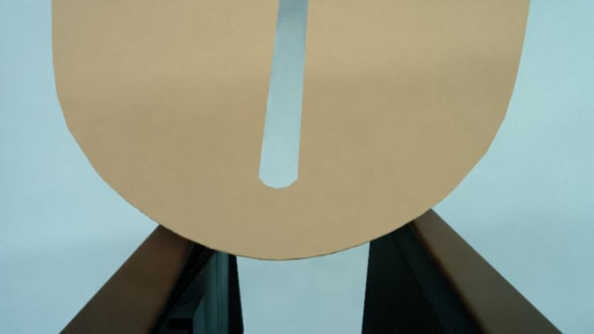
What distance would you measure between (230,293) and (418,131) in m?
0.039

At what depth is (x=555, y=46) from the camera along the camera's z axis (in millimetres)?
169

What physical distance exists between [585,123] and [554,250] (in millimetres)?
62

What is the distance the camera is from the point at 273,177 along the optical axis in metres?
0.183

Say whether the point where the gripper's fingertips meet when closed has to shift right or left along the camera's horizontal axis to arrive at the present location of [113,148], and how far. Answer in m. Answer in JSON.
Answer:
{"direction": "left", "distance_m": 0.019}

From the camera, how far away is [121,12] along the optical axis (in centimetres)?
5.2

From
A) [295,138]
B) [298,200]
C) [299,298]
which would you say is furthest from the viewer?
[299,298]

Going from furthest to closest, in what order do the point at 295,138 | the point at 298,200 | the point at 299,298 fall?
the point at 299,298, the point at 295,138, the point at 298,200

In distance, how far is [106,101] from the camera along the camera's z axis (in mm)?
44

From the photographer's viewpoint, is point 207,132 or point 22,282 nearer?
point 207,132

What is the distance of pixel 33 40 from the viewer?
0.541ft

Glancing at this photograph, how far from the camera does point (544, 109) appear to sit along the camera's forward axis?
176 mm

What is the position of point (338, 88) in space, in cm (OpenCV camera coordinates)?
(0.5, -0.9, 4.6)

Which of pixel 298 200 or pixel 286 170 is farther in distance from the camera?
pixel 286 170

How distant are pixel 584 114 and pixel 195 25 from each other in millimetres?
187

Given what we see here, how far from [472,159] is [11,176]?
200mm

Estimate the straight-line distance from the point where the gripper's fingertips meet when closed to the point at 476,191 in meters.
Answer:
0.145

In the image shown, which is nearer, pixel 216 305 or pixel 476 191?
pixel 216 305

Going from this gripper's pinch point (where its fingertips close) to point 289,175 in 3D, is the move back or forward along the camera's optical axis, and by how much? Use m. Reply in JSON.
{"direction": "forward", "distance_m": 0.116}

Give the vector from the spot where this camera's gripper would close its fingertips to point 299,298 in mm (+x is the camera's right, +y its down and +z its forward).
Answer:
(0, 48, 134)

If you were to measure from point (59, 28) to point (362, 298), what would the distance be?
0.182 meters

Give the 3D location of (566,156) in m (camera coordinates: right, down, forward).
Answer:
(0.121, -0.005, 0.182)

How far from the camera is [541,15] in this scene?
16.6 cm

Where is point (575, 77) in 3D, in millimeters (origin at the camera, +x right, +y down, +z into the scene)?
(118, -38, 173)

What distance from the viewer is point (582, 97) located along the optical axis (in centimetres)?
17.5

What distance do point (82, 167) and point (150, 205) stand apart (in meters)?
0.164

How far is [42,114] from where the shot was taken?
173mm
